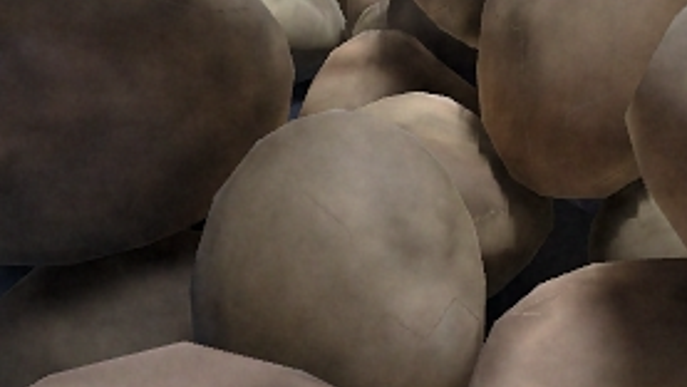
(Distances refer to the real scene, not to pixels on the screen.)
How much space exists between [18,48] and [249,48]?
2.6 cm

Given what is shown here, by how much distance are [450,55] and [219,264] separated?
11.1 centimetres

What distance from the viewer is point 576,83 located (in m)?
0.083

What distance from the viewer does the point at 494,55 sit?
9.8cm

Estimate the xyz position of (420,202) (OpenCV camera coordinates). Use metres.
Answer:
(0.009, 0.001, 0.067)

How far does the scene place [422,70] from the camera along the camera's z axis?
0.462ft

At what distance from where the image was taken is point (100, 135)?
82mm

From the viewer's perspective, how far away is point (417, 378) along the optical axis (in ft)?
0.217

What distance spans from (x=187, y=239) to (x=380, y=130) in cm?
4.4

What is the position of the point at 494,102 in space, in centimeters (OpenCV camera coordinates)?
(2.5, -1.5, 9.8)

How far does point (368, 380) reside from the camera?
65mm

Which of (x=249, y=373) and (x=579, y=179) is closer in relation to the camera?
(x=249, y=373)

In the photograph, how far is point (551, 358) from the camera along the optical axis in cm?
6.1

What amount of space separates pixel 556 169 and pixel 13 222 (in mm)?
70

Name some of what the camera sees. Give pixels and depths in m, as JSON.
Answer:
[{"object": "loose potato", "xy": [13, 95], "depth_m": 0.080}]

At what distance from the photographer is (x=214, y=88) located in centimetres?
8.9
